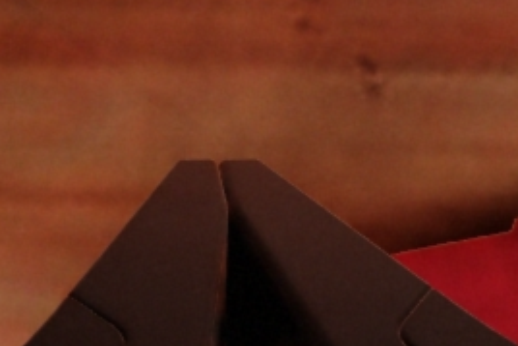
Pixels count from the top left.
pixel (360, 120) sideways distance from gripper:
2.2 cm right
